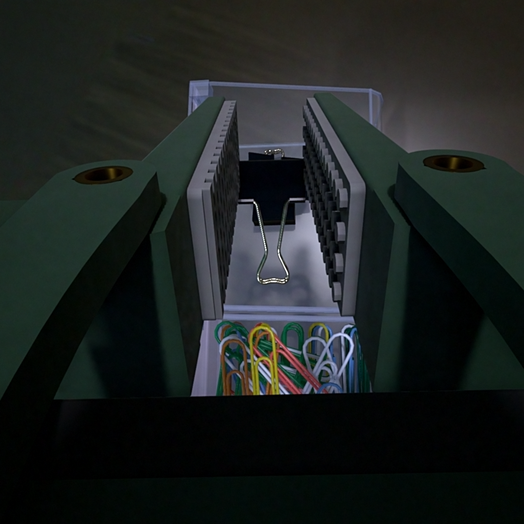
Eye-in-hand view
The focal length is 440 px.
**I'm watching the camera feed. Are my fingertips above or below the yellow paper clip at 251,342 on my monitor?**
The fingertips appear above the yellow paper clip at 251,342 in the image.

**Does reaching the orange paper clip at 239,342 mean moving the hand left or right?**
The orange paper clip at 239,342? left.

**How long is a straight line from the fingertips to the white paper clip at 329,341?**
Roughly 8 cm.

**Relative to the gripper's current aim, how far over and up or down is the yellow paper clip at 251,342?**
Move 1 cm to the left and 8 cm down.

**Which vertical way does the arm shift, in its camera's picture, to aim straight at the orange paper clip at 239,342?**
The answer is down.

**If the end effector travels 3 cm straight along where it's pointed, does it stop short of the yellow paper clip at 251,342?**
no

